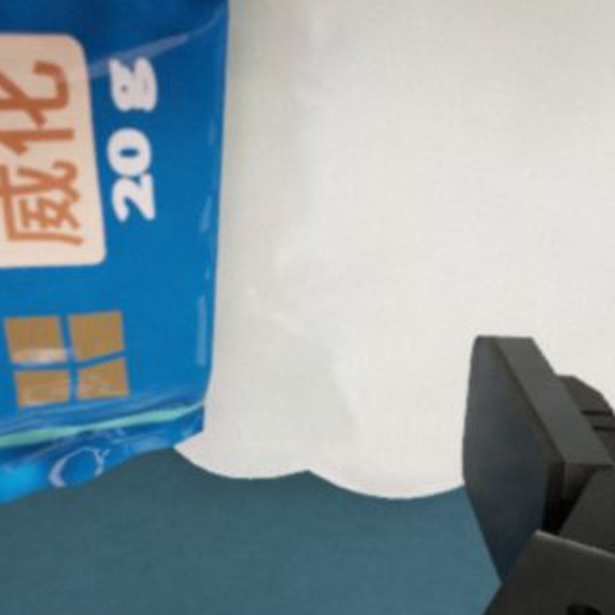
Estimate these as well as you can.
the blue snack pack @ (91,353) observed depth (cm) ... 20.6
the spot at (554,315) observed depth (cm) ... 23.5
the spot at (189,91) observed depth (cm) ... 18.4
